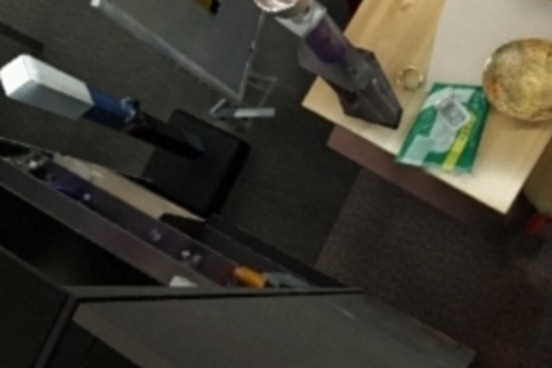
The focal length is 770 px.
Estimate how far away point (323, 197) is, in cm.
306.4
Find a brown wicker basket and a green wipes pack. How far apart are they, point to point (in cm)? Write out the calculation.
Brown wicker basket: at (522, 50), depth: about 193.2 cm
Green wipes pack: at (440, 145), depth: about 194.8 cm
Offset in the image plane: about 31.5 cm
Depth offset = 194.8 - 193.2 = 1.6 cm
Distance = sqrt(offset in the image plane^2 + depth offset^2) = sqrt(31.5^2 + 1.6^2) = 31.5 cm
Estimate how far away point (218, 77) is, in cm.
282.1
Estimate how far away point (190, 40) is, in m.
2.55
